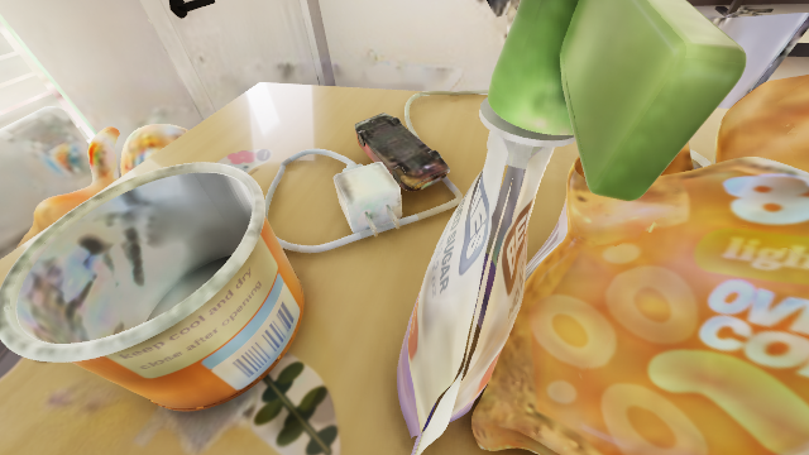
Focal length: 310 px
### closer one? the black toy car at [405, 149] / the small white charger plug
the small white charger plug

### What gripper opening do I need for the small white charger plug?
That'd be about 0.034 m.

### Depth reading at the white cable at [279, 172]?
Looks like 0.228 m.

